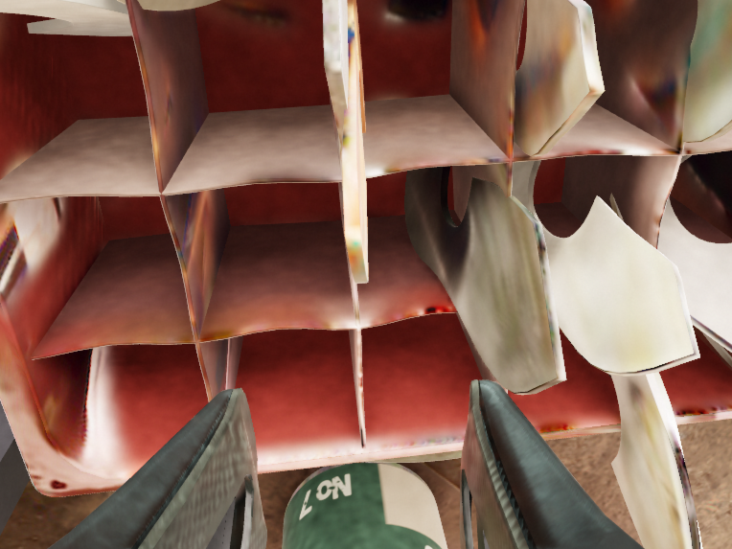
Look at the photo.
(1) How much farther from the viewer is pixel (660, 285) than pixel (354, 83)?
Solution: 4 cm
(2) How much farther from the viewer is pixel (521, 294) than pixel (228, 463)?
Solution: 12 cm
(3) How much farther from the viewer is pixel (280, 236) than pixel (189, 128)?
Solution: 6 cm
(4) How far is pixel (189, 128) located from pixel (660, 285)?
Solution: 18 cm
